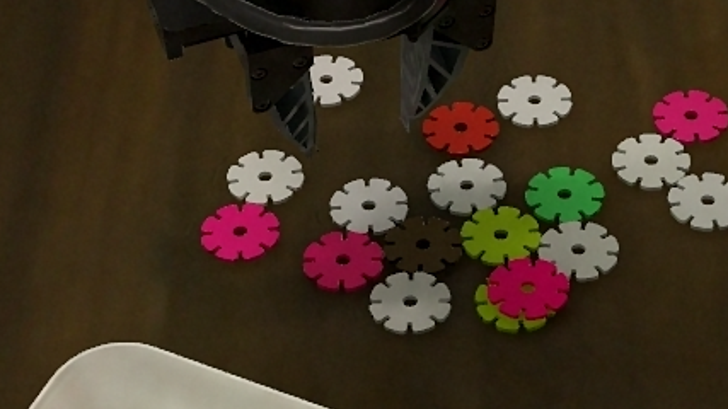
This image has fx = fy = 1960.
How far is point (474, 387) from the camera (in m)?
0.74
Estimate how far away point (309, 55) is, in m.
0.67
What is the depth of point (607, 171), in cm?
81.2
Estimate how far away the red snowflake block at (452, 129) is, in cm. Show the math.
Physical size ≈ 3.3 cm
Opposite edges: (422, 129), (499, 129)
Size in the image = 499 - 422 = 77 px
Distance = focal length * physical size / size in the image = 1960 * 3.3 / 77 = 84.0 cm
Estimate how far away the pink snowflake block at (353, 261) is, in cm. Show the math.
Physical size ≈ 2.6 cm
Opposite edges: (315, 261), (380, 261)
Size in the image = 380 - 315 = 65 px
Distance = focal length * physical size / size in the image = 1960 * 2.6 / 65 = 78.4 cm
